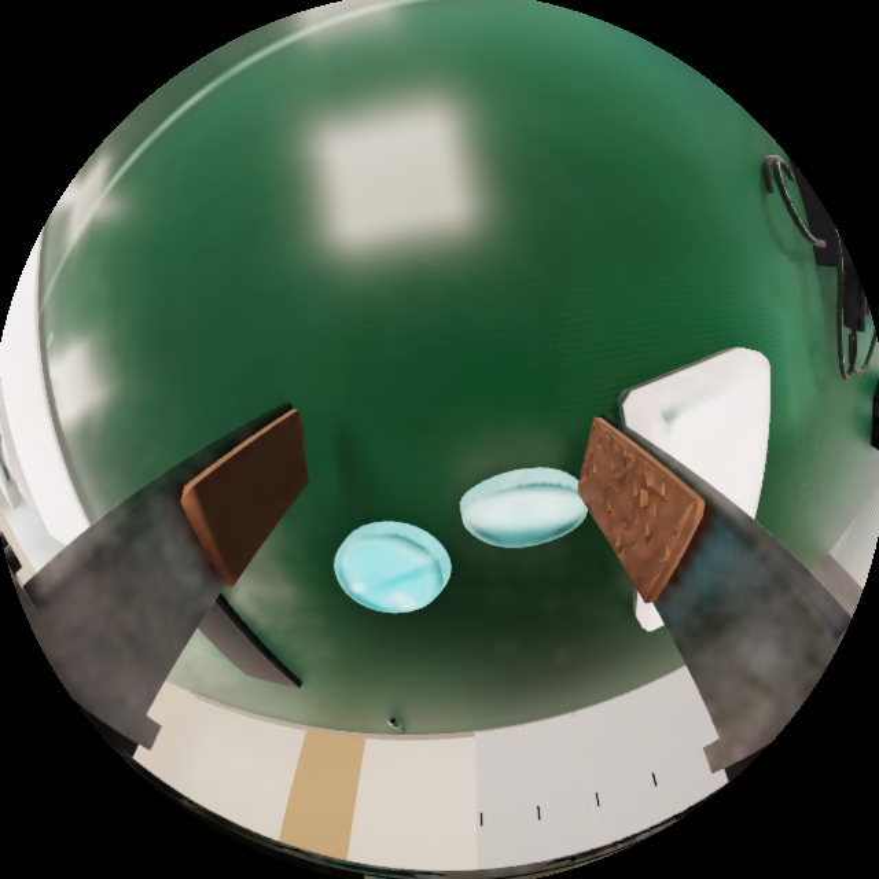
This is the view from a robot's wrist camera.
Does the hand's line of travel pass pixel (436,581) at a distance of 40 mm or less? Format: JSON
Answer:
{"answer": false}
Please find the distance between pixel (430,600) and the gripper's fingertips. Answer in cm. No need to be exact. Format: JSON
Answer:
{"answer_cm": 10}
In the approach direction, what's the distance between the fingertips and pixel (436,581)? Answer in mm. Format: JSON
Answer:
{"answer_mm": 25}
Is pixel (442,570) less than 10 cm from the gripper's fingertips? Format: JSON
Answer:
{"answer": true}
